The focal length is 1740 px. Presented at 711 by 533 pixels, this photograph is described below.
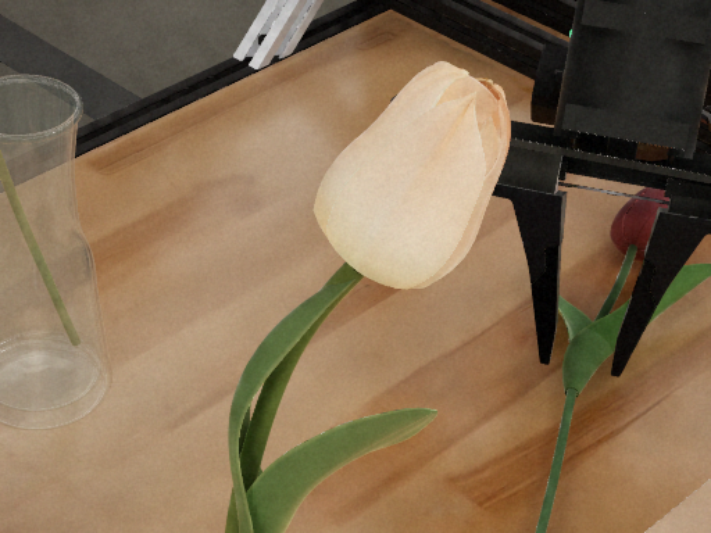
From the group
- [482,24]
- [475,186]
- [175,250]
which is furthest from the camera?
[482,24]

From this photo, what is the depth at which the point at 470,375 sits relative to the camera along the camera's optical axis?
2.472 feet

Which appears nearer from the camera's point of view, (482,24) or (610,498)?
(610,498)

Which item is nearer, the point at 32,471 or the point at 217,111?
the point at 32,471

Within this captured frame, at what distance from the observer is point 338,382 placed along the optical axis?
0.74 m

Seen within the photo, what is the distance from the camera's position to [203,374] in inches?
29.32

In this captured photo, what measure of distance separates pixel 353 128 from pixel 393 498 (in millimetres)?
274

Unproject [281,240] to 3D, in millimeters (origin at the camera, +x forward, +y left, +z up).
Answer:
(825, 35, 12)

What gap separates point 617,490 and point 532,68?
12.70 inches

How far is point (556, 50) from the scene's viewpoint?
75.8 centimetres

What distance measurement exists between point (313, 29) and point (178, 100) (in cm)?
11.0

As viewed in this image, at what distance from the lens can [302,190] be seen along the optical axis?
86.0 centimetres

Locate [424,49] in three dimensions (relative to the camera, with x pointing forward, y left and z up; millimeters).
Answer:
(979, -39, 123)

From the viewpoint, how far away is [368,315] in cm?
78.3

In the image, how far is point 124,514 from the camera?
0.68 metres

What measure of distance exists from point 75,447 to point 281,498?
0.35 m

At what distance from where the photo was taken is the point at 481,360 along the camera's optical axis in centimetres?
76.2
